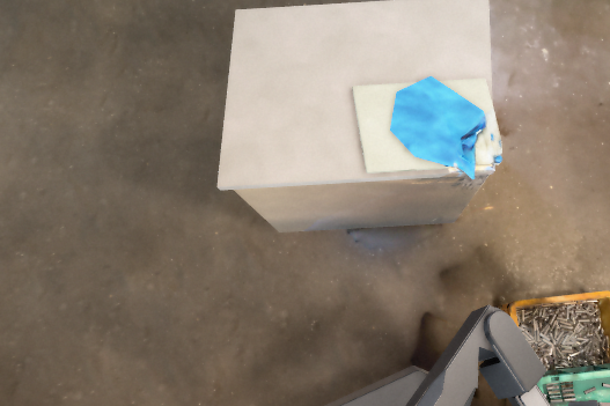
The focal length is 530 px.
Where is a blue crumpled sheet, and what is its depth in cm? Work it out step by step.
Position in the image: (433, 119)
Edge pixels: (393, 105), (476, 137)
Span in pixels = √((476 - 393)² + (137 - 105)²) = 89 px
True span ≈ 19.5 cm
Depth = focal length × true span / span in pixels = 530 × 19.5 / 89 = 116.1 cm
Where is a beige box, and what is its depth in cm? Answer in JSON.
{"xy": [272, 141], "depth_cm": 116.6}
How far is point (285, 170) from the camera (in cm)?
114.9
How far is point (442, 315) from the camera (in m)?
1.68
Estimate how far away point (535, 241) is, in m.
1.73
